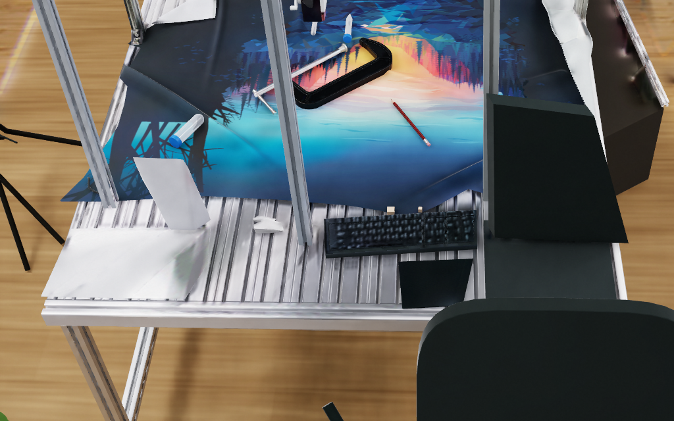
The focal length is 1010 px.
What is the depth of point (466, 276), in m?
2.094
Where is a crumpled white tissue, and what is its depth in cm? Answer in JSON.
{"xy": [263, 225], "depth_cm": 221.1}
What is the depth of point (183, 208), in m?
2.166
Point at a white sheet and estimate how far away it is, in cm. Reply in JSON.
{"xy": [144, 263], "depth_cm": 218.1}
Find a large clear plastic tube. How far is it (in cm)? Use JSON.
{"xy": [184, 130], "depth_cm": 241.8}
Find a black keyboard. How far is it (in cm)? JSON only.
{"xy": [398, 235], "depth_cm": 215.6}
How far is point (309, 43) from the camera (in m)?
2.649
